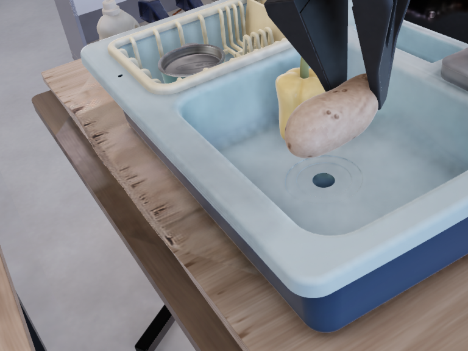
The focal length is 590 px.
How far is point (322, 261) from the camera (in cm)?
31.9
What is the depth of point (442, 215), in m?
0.34
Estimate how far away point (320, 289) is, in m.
0.31
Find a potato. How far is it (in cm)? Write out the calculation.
Location: (357, 105)
Edges: (285, 142), (376, 97)
Size in pixels = sqrt((376 - 285)**2 + (142 - 97)**2) = 102 px
Physical size ~ 6.0 cm
Distance = focal length * physical size / size in pixels = 590 * 6.0 / 102 = 34.7 cm
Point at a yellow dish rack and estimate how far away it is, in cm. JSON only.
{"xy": [262, 31], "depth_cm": 58.0}
